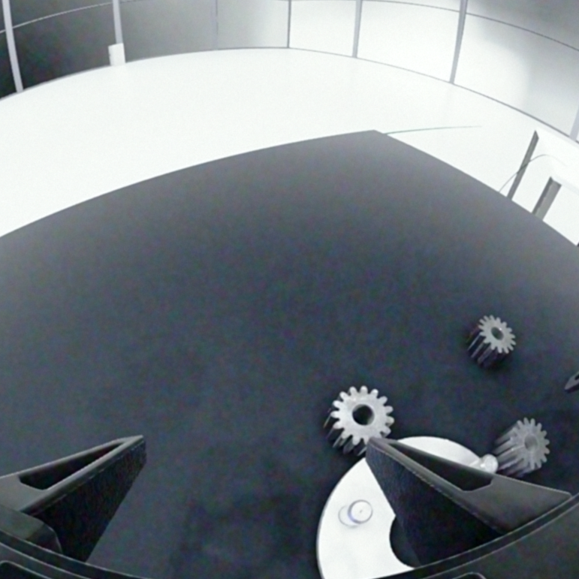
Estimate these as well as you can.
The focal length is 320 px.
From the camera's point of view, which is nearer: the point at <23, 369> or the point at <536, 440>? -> Going with the point at <536, 440>.
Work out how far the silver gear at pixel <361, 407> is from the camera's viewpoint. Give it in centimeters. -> About 19.9 cm from the camera.
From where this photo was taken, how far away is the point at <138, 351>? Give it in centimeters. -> Approximately 23.5 cm.
